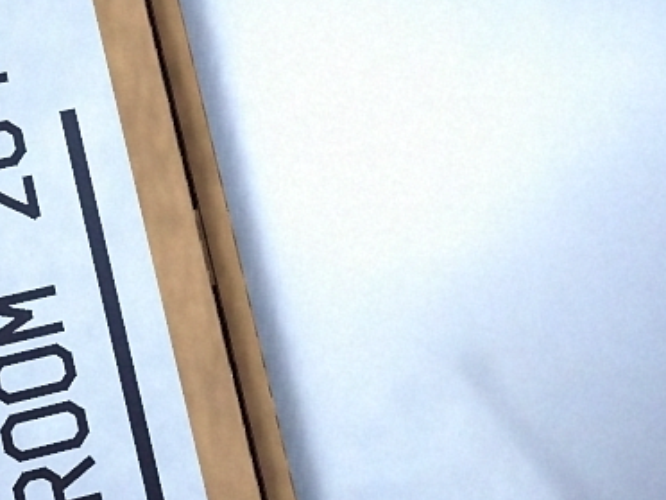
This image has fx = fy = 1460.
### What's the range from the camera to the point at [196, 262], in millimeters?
Depth: 179 millimeters.

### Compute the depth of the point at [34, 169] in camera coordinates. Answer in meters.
0.177 meters from the camera.

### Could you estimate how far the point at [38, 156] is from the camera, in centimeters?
I'd estimate 17.7 centimeters.

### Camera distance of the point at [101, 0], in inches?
Looks like 7.1 inches.

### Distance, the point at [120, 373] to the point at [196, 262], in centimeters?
Estimated: 1.6 centimeters.

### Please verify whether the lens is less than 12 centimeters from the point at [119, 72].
no

